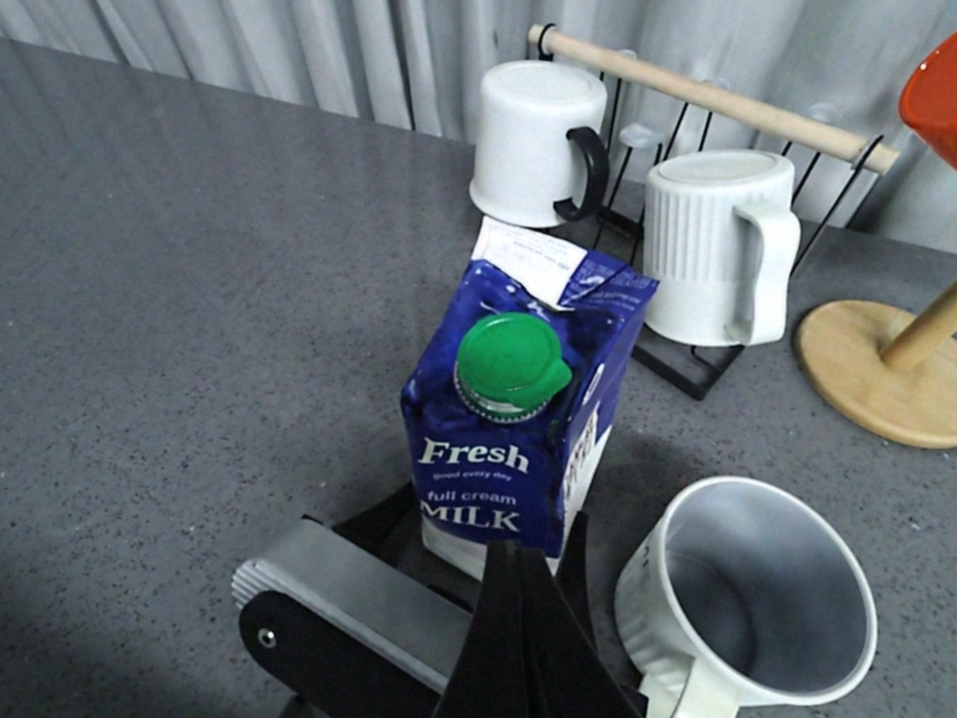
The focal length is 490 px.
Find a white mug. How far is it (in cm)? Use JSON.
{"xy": [554, 109], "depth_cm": 30.6}
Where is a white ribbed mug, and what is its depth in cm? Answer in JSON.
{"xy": [708, 212], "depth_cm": 25.7}
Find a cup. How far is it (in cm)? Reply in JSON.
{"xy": [753, 606], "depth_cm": 26.1}
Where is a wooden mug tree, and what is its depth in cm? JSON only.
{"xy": [908, 375], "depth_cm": 35.9}
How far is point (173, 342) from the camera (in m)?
0.392
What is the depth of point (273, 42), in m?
0.616
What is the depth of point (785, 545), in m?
0.230
